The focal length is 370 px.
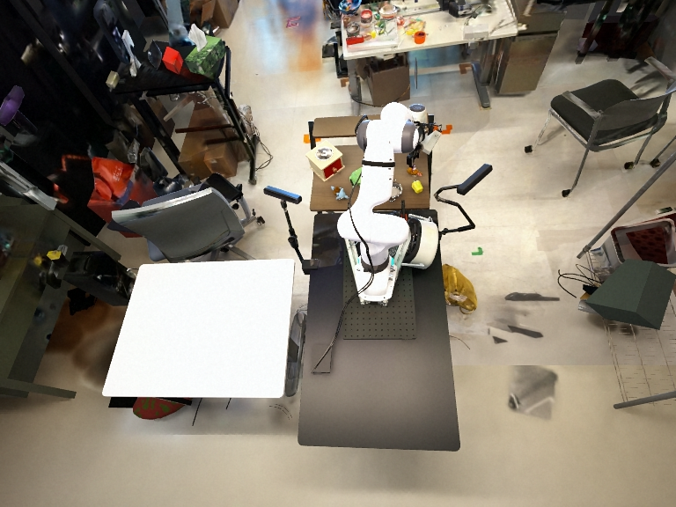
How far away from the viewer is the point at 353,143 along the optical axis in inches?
122.54

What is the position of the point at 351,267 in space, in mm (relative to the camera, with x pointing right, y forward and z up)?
(62, 1712, -62)

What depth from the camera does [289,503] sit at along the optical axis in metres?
1.979

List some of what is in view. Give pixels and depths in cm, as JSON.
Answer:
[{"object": "drawer box", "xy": [336, 166], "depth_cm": 205.1}]

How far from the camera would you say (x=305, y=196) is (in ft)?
9.570

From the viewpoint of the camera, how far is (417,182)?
193.3 cm

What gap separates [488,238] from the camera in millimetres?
2554

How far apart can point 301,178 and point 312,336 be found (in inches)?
67.56

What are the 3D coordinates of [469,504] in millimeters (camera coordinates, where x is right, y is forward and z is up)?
(662, 1882, -1264)

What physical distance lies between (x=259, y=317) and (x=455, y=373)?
1.211 meters

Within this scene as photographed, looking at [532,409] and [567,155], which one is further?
[567,155]

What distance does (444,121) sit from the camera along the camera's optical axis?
3.100 metres

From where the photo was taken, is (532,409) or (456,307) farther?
(456,307)

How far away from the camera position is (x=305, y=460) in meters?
2.064

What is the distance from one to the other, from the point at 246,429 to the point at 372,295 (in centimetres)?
124.6

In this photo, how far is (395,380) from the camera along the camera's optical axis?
4.841 ft

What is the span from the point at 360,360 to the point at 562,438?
128.9cm

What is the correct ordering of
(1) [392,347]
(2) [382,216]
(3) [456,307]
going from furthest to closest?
(3) [456,307] → (1) [392,347] → (2) [382,216]
